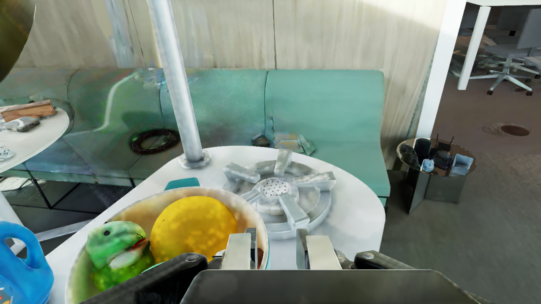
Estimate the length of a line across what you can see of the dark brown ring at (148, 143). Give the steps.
True size ≈ 28.5 cm
Edge pixels: (132, 148), (174, 136)
Size in the image = √((174 - 132)² + (148 - 136)²) = 44 px
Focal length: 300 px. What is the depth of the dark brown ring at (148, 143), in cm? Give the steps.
Distance = focal length × true size / size in the image = 300 × 28.5 / 44 = 194.3 cm
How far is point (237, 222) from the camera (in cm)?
24.6
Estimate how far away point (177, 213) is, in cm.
20.8
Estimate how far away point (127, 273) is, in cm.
19.4
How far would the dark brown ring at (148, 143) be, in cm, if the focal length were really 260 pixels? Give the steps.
Distance = focal length × true size / size in the image = 260 × 28.5 / 44 = 168.4 cm
